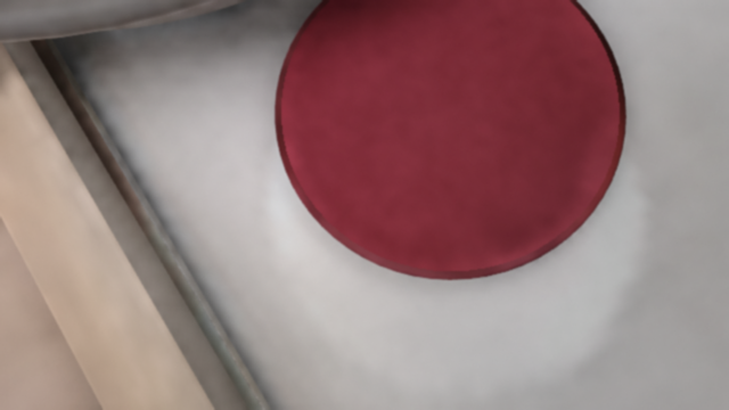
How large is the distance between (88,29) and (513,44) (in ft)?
0.315

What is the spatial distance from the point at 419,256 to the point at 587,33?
0.235ft

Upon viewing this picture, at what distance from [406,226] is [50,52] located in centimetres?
10.8

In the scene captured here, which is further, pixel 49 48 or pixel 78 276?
pixel 49 48

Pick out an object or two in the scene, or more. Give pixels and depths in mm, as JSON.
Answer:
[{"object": "red round coaster", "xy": [406, 142], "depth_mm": 113}]

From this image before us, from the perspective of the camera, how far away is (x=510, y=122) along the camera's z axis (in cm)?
11.3

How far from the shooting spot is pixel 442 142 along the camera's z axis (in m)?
0.113

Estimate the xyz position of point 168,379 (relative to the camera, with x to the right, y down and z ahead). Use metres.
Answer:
(-0.040, 0.036, 0.092)

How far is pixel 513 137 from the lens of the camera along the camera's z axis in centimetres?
11.2

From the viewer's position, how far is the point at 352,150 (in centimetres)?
11.4

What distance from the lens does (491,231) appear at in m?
0.108

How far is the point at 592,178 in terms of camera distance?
0.358ft

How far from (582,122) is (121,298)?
0.374 feet

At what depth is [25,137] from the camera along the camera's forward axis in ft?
0.341

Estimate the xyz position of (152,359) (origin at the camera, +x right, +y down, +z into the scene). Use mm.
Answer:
(-44, 32, 93)

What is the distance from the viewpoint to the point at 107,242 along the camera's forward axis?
98 mm

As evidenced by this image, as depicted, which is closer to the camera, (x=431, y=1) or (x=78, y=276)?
(x=78, y=276)
